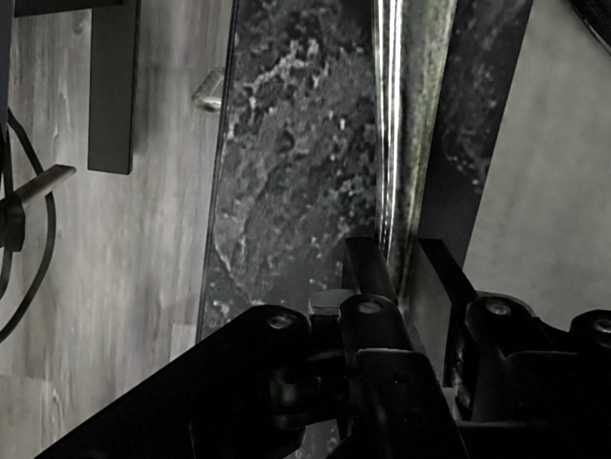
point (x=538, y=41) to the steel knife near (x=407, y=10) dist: 21 centimeters.
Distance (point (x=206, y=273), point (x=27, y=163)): 100 centimeters.
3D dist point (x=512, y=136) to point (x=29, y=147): 32 centimeters.
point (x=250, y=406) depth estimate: 13 centimeters.
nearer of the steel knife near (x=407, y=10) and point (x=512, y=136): The steel knife near (x=407, y=10).
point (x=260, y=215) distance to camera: 20 centimeters.
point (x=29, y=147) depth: 43 centimeters.
